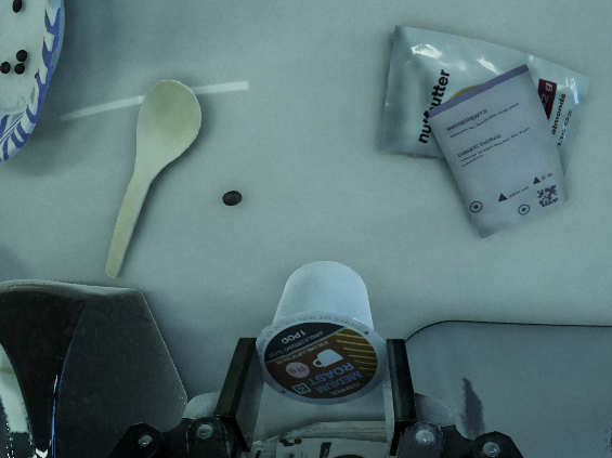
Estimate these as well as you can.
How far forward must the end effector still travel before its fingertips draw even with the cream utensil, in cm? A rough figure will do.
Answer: 8
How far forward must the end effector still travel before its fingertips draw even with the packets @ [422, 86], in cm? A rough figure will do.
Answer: 7
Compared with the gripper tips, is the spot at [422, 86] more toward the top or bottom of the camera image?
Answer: Top.
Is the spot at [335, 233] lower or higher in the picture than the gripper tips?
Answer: Higher.
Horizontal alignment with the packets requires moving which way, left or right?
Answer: right
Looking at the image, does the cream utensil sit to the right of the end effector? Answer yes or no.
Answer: No.
